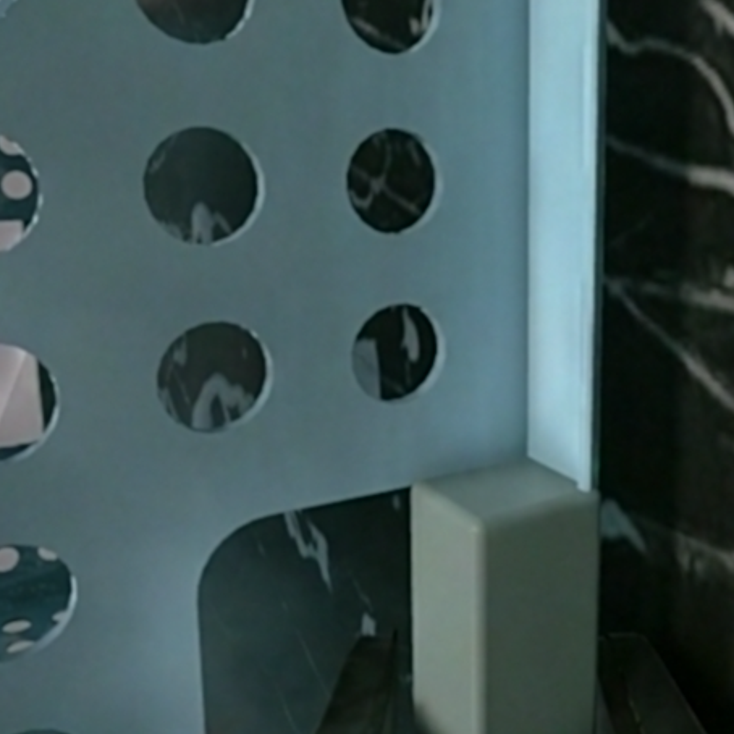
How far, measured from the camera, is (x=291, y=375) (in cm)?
7.4

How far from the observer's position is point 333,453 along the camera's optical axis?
77mm

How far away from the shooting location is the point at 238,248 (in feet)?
0.229

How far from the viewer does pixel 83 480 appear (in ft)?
0.228

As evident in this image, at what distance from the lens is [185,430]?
0.234 feet

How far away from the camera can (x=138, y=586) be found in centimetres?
7.3

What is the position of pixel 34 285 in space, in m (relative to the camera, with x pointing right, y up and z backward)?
(-0.023, 0.006, -0.065)

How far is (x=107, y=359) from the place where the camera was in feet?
0.223

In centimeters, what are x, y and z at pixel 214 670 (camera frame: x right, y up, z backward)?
(-3.8, -7.9, -24.8)

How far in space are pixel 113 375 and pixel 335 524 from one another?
107mm

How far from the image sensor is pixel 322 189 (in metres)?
0.071

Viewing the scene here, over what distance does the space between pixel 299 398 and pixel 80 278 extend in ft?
0.063

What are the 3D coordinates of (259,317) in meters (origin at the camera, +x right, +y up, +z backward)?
(-0.008, 0.004, -0.072)

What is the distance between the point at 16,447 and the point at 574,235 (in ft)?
0.986

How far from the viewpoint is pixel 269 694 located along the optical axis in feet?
0.701
